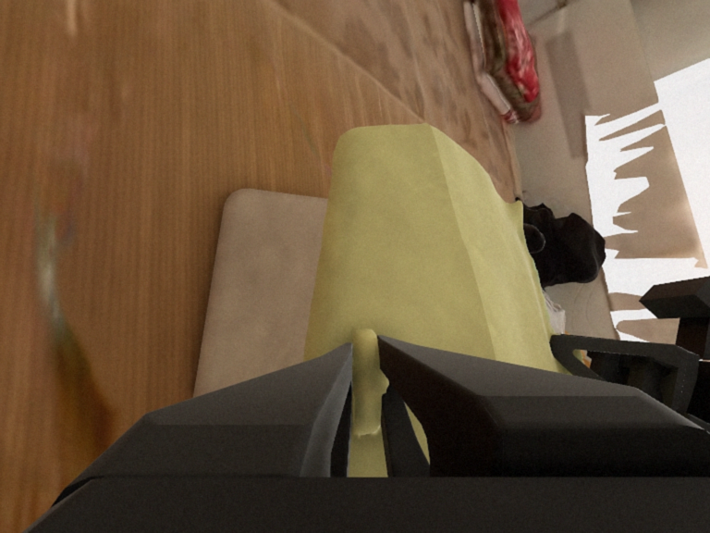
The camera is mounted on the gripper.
The spot at (455,338) sits 0.109 meters from the camera.
From where the picture was taken, the red cloth at pixel (520,60) is about 0.990 meters away.
The distance from the camera to the spot at (266,304) minus the distance to the spot at (459,350) comes out to 0.110 meters.
The red cloth at pixel (520,60) and the spot at (455,338) sit about 1.351 meters from each other.
Looking through the camera, the spot at (618,379) is about 0.219 meters away.
